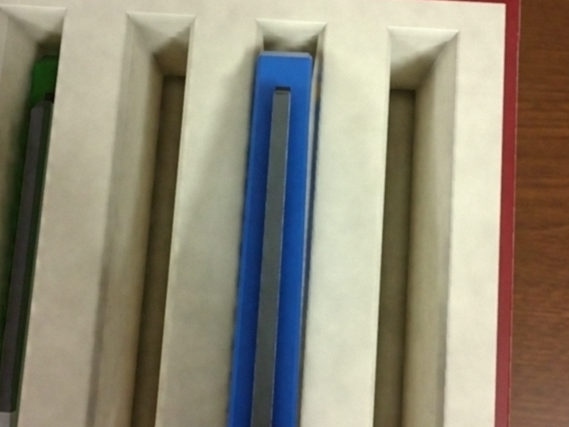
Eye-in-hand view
the spot at pixel (x=105, y=322) camera range - 4.4 inches
the spot at pixel (x=26, y=331) depth (from camera) - 4.8 inches
distance camera to the spot at pixel (x=135, y=63) - 4.9 inches
depth of the spot at pixel (x=67, y=342) - 4.3 inches
range to the spot at pixel (x=45, y=333) - 4.3 inches
the spot at pixel (x=415, y=407) camera depth - 4.9 inches
viewer distance to the spot at pixel (x=4, y=406) - 4.6 inches
